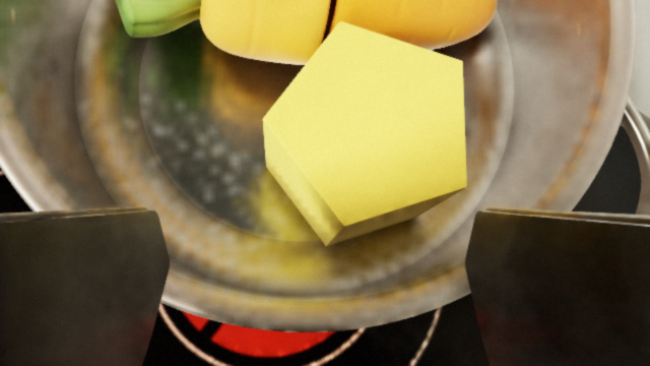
farther from viewpoint point 160,105 vs point 63,164: Point 160,105
the yellow block located at 344,153 observed depth: 11 cm
point 245,168 depth (from camera): 15 cm
lens-to-point 294,13 distance: 12 cm
range to point 431,334: 15 cm
